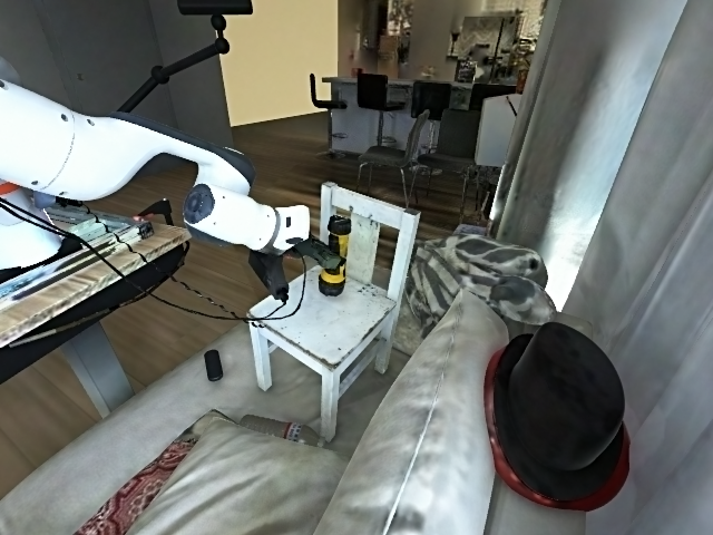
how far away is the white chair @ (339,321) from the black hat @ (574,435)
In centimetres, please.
around 48.8 centimeters
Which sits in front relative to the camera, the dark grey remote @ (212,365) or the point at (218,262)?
the dark grey remote @ (212,365)
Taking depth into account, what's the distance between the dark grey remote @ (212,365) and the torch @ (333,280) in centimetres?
around 43.1 centimeters
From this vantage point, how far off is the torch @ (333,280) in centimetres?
around 80.3 centimeters
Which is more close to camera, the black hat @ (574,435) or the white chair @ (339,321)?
the black hat
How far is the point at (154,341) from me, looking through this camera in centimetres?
around 161.0 centimeters
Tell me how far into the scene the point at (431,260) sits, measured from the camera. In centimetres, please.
around 96.9 centimeters
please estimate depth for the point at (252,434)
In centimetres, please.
around 68.2 centimeters
